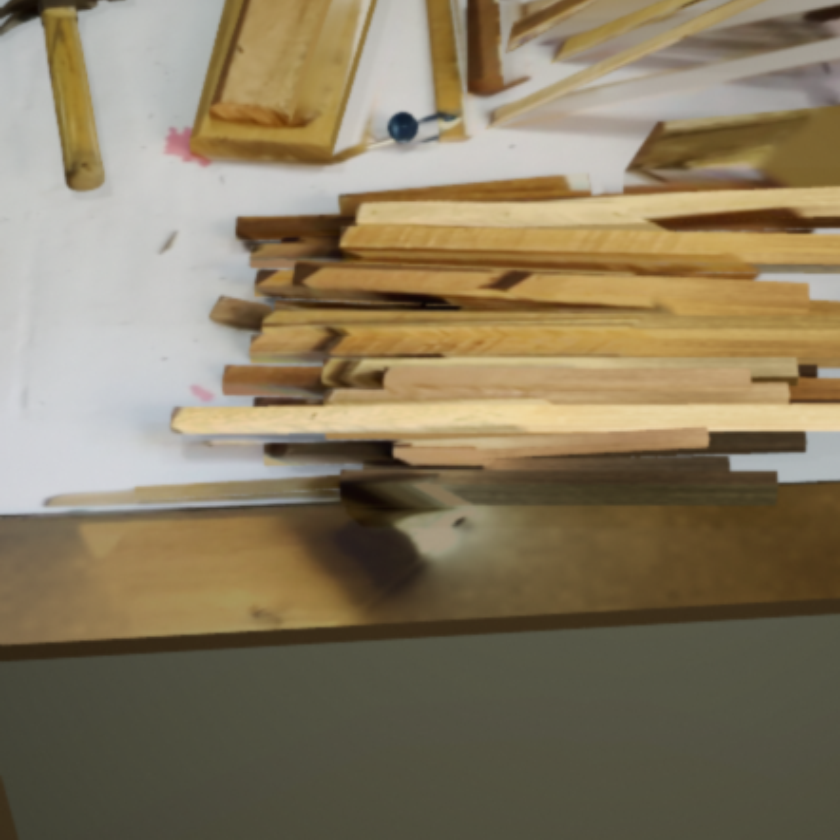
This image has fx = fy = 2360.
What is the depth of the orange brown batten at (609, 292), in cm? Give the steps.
Physical size ≈ 37.9 cm
Edges: (292, 279), (809, 301)
Size in pixels = √((809 - 292)² + (301 - 279)²) = 517 px
Depth = focal length × physical size / size in pixels = 2360 × 37.9 / 517 = 173.0 cm
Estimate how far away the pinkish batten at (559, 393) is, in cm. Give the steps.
Physical size ≈ 32.9 cm
Edges: (323, 395), (788, 393)
Size in pixels = √((788 - 323)² + (395 - 393)²) = 465 px
Depth = focal length × physical size / size in pixels = 2360 × 32.9 / 465 = 167.0 cm
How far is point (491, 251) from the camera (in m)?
1.775
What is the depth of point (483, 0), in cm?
199.4
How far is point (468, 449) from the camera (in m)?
1.633
